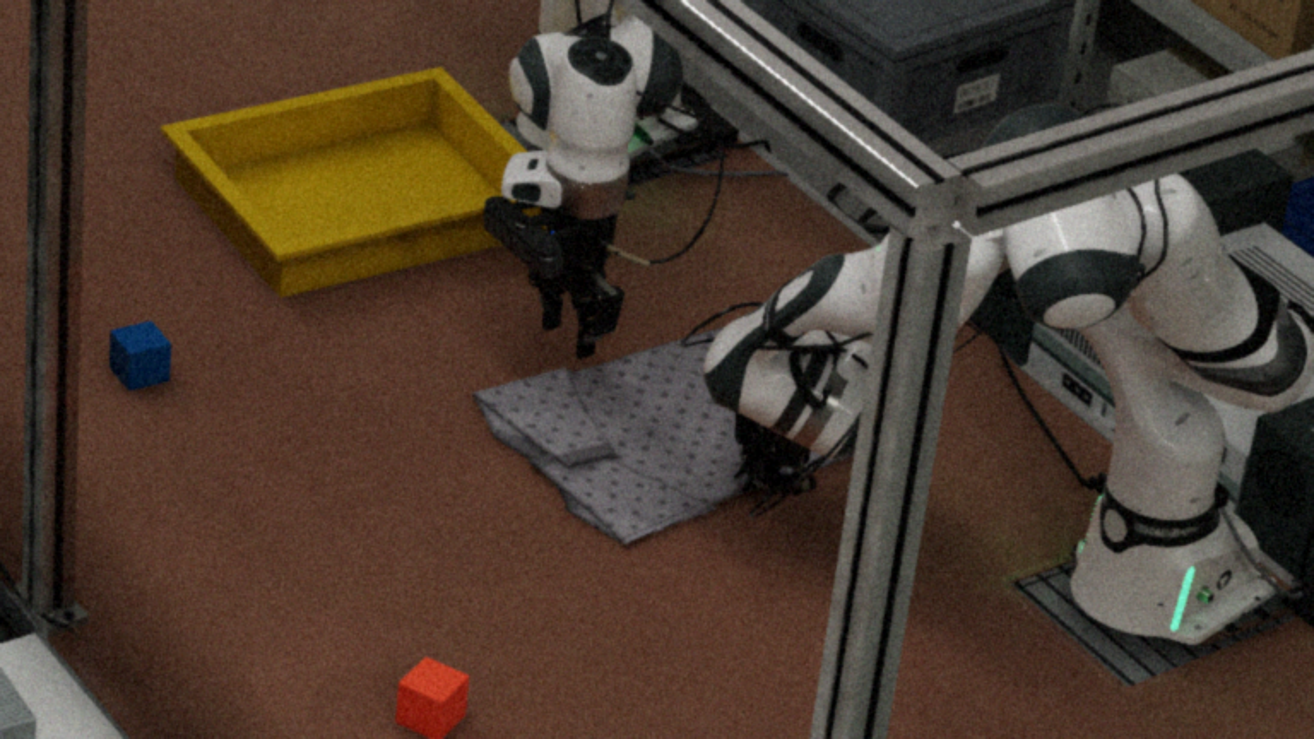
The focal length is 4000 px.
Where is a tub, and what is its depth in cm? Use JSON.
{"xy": [344, 180], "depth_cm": 474.2}
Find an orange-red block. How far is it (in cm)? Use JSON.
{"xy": [428, 685], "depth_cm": 389.8}
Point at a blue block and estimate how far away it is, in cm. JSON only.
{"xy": [146, 365], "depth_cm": 433.8}
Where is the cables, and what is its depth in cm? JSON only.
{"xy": [1003, 356], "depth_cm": 455.6}
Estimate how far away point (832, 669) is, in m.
2.825
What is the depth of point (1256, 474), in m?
4.739
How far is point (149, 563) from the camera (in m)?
4.098
